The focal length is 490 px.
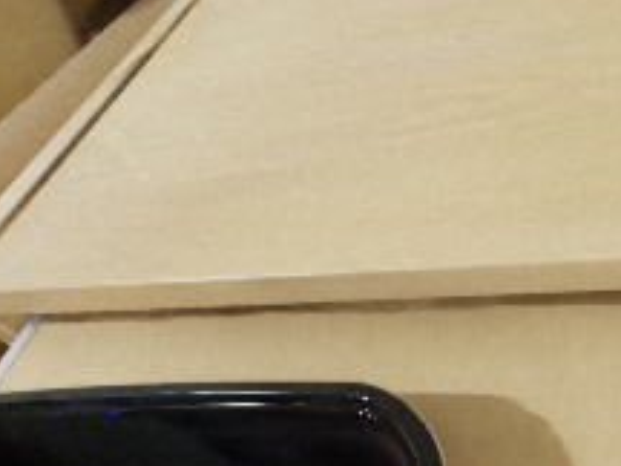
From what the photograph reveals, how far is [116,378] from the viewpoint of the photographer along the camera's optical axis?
0.836 feet

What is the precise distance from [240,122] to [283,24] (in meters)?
0.117

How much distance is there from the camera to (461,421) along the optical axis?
164 mm

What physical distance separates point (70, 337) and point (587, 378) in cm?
25.4

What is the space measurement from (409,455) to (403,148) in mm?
151

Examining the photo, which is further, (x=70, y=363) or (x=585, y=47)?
(x=70, y=363)

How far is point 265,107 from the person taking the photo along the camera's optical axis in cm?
31.2

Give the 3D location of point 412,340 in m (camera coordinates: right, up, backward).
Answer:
(0.045, -0.046, -0.199)

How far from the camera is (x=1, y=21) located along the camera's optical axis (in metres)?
0.680

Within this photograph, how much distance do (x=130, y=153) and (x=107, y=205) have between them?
0.045m

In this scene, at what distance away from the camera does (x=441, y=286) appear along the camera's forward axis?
18.3 centimetres

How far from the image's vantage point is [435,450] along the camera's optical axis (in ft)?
0.393

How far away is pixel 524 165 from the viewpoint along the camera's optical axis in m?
0.197

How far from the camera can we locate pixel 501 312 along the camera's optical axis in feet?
0.624

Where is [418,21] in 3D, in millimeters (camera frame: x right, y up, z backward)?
(74, 128, -324)

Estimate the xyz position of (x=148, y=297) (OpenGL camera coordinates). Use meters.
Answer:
(-0.065, -0.032, -0.246)

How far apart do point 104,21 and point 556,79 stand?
574 millimetres

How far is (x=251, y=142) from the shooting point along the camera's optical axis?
29.0 centimetres

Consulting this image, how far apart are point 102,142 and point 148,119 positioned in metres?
0.029
